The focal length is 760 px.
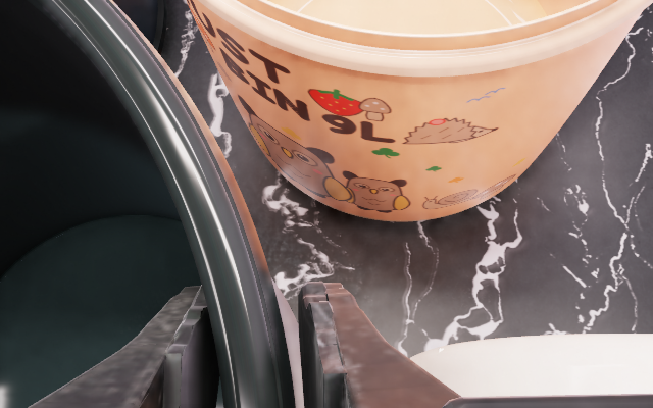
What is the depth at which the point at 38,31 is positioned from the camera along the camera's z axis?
0.573ft

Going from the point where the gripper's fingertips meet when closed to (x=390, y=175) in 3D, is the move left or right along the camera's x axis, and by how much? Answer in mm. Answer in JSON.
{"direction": "right", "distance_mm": 44}

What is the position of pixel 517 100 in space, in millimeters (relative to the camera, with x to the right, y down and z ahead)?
(76, -41, 303)

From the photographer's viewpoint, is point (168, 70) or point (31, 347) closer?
point (168, 70)

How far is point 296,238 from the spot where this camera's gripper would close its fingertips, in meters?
0.341

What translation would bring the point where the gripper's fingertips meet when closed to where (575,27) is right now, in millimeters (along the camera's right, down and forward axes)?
(95, -70, 111)

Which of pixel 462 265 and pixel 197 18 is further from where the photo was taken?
pixel 462 265

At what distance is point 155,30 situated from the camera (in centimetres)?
52.2

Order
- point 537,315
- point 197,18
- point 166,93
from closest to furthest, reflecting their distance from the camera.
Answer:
point 166,93 → point 197,18 → point 537,315

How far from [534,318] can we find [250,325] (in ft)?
1.222

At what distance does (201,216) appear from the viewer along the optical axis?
0.385 ft

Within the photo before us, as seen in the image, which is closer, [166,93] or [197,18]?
[166,93]

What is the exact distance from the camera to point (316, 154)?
1.223 ft

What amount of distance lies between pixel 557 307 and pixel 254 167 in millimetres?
208

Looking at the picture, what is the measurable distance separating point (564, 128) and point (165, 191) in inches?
11.12

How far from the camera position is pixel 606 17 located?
0.253 m

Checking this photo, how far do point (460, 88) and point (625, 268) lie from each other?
242 millimetres

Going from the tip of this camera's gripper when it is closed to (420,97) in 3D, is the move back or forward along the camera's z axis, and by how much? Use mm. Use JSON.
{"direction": "forward", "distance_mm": 146}

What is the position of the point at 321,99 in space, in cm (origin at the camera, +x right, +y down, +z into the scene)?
(-0.2, -4.2, 30.5)

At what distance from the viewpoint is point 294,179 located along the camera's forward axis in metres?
0.450

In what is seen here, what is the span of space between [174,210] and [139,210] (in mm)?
28

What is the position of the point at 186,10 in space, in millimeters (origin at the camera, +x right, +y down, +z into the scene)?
(-99, -136, 540)

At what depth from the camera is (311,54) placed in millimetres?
258

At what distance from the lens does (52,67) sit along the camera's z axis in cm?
20.6

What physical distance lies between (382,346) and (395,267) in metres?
0.368

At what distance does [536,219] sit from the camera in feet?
1.565

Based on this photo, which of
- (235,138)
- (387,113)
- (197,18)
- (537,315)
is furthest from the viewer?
(235,138)
